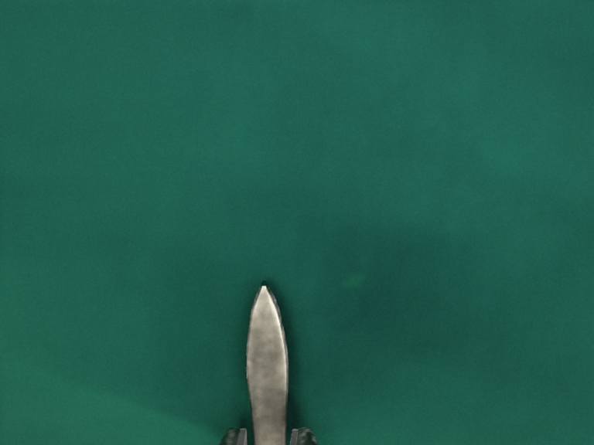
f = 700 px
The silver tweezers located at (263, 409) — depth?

around 14.1 cm

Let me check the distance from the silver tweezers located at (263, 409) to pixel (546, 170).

around 7.1 cm

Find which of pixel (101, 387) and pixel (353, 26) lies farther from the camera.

pixel (101, 387)

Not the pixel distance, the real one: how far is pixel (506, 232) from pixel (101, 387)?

around 8.6 cm

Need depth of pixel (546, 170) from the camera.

around 11.9 cm

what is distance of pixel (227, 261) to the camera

around 12.9 cm

